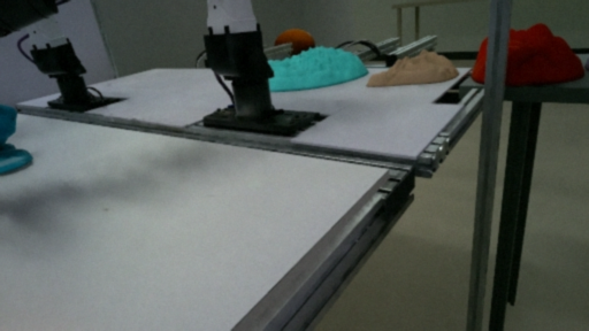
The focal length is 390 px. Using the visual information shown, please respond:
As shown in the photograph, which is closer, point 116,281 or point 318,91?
point 116,281

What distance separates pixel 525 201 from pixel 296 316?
0.991 meters

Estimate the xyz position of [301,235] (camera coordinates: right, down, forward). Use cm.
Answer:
(0.7, 6.2, 34.6)

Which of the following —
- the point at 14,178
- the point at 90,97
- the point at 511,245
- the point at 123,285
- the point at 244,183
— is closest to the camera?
the point at 123,285

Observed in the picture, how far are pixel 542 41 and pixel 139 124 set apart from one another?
0.797 meters

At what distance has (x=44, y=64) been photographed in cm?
92.9

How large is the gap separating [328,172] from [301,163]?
0.157ft

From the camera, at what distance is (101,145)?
2.216 ft

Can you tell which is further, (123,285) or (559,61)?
(559,61)

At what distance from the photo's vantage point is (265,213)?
39.0cm

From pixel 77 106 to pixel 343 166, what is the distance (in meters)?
0.774

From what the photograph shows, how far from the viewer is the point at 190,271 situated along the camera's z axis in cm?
31.6

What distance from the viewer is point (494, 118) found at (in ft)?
2.356

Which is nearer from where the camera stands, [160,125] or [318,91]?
[160,125]

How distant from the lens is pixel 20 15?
38.4cm

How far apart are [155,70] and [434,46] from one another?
0.992m

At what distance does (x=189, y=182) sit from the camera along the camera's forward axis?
0.484 metres

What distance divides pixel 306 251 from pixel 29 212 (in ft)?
1.153

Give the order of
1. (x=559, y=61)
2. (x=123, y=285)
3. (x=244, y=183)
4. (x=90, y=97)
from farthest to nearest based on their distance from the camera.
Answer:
1. (x=90, y=97)
2. (x=559, y=61)
3. (x=244, y=183)
4. (x=123, y=285)

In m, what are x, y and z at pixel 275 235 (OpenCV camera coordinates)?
(-0.017, 0.063, 0.351)

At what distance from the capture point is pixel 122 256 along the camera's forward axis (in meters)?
0.348

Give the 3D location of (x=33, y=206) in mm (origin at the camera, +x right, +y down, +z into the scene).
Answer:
(-318, 50, 473)

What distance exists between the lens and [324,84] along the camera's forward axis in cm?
86.0
